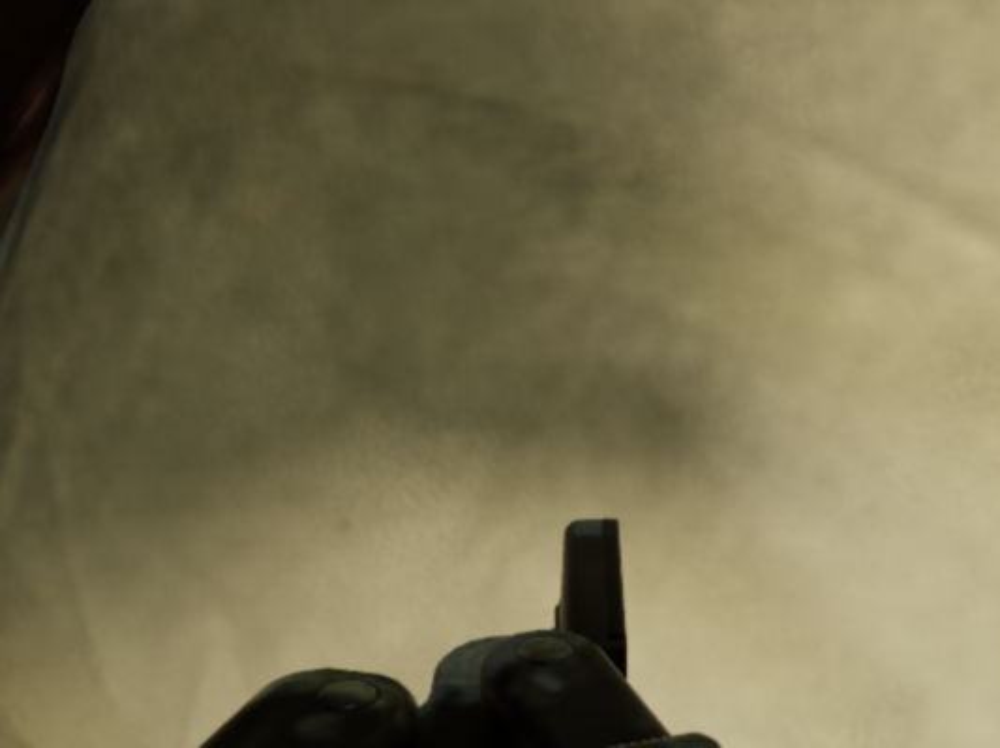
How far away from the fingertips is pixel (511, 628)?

Roughly 0.100 m.

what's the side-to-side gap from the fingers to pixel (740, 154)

Left 0.004 m.

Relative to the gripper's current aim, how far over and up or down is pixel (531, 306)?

Left 0.038 m, then up 0.021 m.

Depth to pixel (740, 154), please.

Roughly 0.221 m.

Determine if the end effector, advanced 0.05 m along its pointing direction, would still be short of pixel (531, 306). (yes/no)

Yes.

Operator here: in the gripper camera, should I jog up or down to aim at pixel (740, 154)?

Up.

